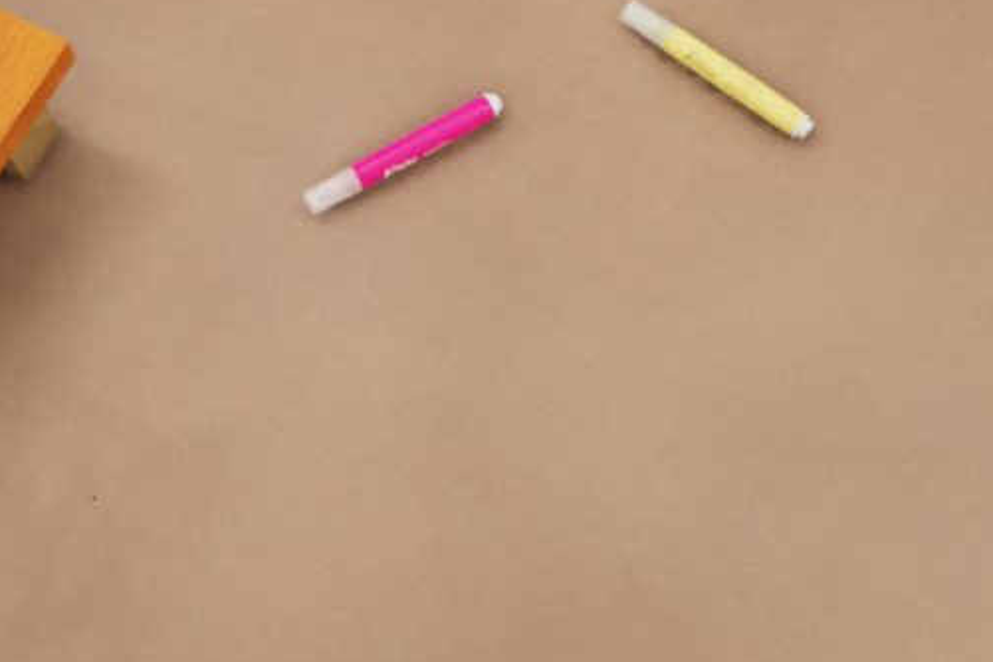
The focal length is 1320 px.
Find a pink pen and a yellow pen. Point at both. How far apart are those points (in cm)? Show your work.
Pink pen: at (433, 139), depth ≈ 80.3 cm
Yellow pen: at (698, 54), depth ≈ 81.3 cm
Gap in the image plane ≈ 17.2 cm
Depth gap = 81.3 − 80.3 = 1.0 cm
Straight-line distance = √(gap in the image plane² + depth gap²) = √(17.2² + 1.0²) = 17.2 cm
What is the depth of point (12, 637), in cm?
73.0
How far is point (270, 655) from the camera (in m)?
0.720
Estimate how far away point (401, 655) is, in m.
0.716
